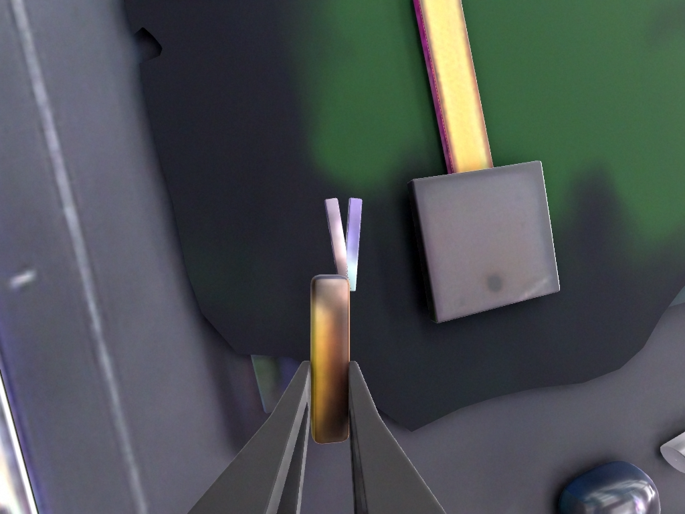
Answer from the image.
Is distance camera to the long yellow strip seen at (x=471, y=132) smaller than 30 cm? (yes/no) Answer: yes
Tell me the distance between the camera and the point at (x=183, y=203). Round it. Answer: 18 cm
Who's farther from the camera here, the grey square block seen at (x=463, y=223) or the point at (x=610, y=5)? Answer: the point at (x=610, y=5)
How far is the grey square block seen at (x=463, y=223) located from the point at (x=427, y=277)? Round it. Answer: 4 cm
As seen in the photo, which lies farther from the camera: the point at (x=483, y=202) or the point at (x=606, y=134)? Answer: the point at (x=606, y=134)
